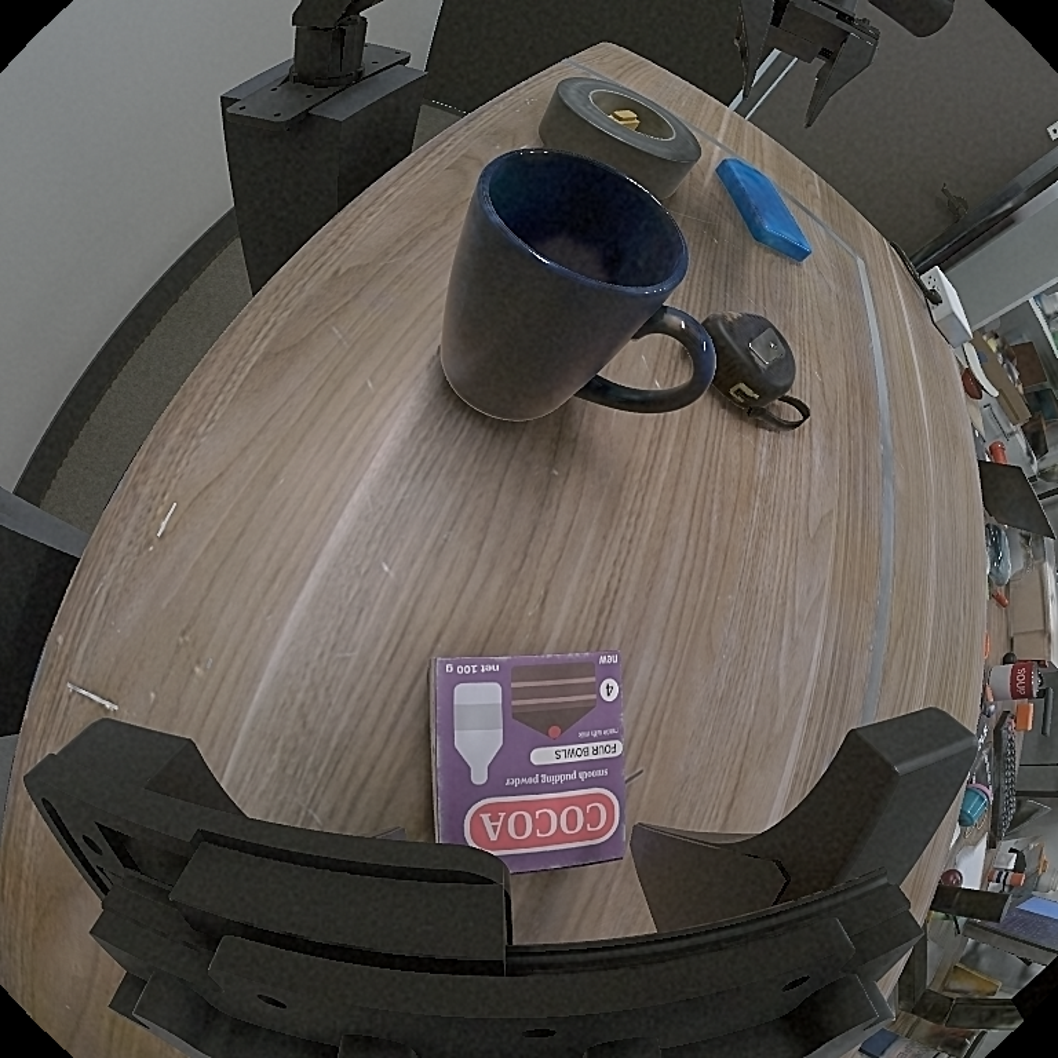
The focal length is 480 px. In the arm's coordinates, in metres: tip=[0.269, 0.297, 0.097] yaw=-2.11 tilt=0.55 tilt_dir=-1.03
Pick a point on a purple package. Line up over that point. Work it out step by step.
Purple package: at (517, 721)
Going straight down, the gripper lands at: (501, 819)
Offset right in the image ≈ 0.006 m
Offset up in the image ≈ 0.039 m
Image right, in the arm's axes = (cos(yaw), sin(yaw)) = (cos(-2.11), sin(-2.11)) = (-0.513, -0.858)
Image up, in the arm's axes = (-sin(yaw), cos(yaw)) = (0.858, -0.513)
Move = offset right · image right + offset up · image up = 0.006 · (-0.513, -0.858) + 0.039 · (0.858, -0.513) = (0.030, -0.025) m
Target = tip + move = (0.269, 0.297) + (0.030, -0.025) = (0.299, 0.272) m
Distance to move = √(0.030² + (-0.025)²) = 0.039 m
Lined up to begin with (within 0.02 m)? 0.039 ≥ 0.02, so no
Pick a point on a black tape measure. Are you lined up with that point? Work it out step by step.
Black tape measure: at (750, 380)
Going straight down, the gripper lands at: (501, 819)
Offset right in the image ≈ 0.154 m
Offset up in the image ≈ 0.213 m
Image right, in the arm's axes = (cos(yaw), sin(yaw)) = (cos(-2.11), sin(-2.11)) = (-0.513, -0.858)
Image up, in the arm's axes = (-sin(yaw), cos(yaw)) = (0.858, -0.513)
Move = offset right · image right + offset up · image up = 0.154 · (-0.513, -0.858) + 0.213 · (0.858, -0.513) = (0.104, -0.241) m
Target = tip + move = (0.269, 0.297) + (0.104, -0.241) = (0.373, 0.056) m
Distance to move = √(0.104² + (-0.241)²) = 0.262 m
Lined up (within 0.02 m)? 0.262 ≥ 0.02, so no
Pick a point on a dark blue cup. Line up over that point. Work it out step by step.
Dark blue cup: at (507, 329)
Going straight down, the gripper lands at: (501, 819)
Offset right in the image ≈ -0.008 m
Offset up in the image ≈ 0.173 m
Image right, in the arm's axes = (cos(yaw), sin(yaw)) = (cos(-2.11), sin(-2.11)) = (-0.513, -0.858)
Image up, in the arm's axes = (-sin(yaw), cos(yaw)) = (0.858, -0.513)
Move = offset right · image right + offset up · image up = -0.008 · (-0.513, -0.858) + 0.173 · (0.858, -0.513) = (0.153, -0.082) m
Target = tip + move = (0.269, 0.297) + (0.153, -0.082) = (0.422, 0.215) m
Distance to move = √(0.153² + (-0.082)²) = 0.174 m
Lined up to begin with (within 0.02 m)? 0.174 ≥ 0.02, so no
